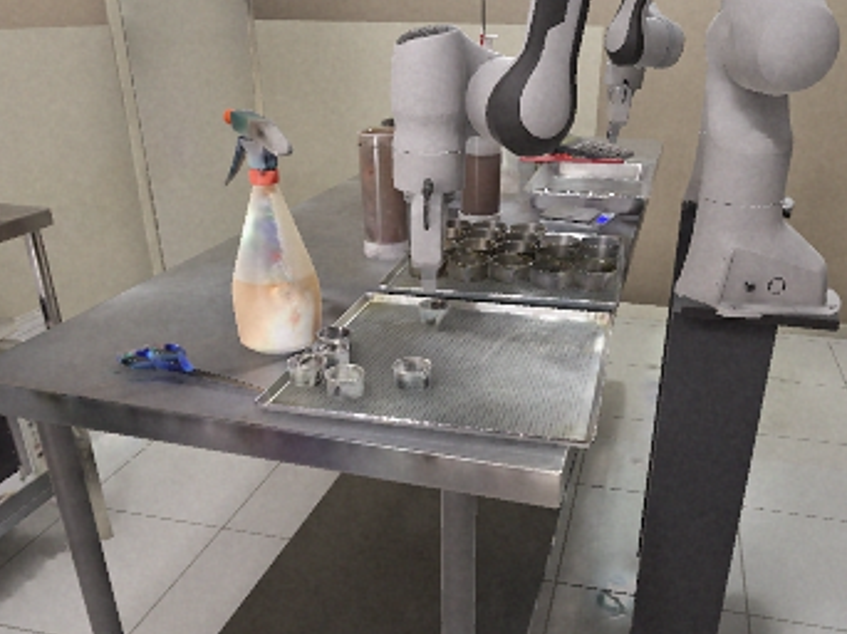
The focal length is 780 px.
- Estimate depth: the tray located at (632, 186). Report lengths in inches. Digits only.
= 71.2
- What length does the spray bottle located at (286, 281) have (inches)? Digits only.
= 7.8
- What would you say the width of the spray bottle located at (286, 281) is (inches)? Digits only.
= 3.5
